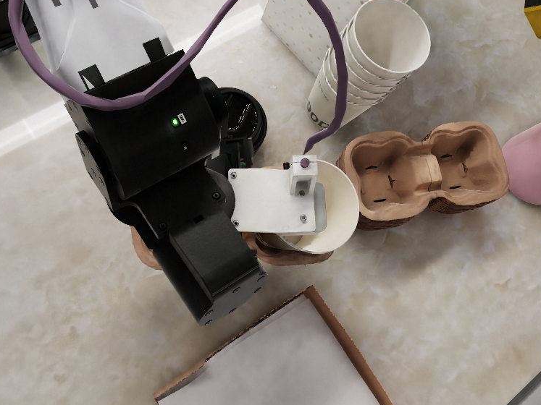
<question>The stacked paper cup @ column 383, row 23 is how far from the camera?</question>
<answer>0.63 meters.</answer>
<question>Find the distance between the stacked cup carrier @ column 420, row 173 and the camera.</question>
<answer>0.68 meters.</answer>
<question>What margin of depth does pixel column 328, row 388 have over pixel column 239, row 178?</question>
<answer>0.17 meters.</answer>
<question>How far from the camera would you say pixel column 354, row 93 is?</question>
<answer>0.63 meters.</answer>
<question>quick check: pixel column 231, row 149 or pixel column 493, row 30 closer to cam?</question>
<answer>Pixel column 231, row 149.</answer>
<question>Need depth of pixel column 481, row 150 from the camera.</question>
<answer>0.72 meters.</answer>
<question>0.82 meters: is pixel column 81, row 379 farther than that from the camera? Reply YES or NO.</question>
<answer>NO.</answer>
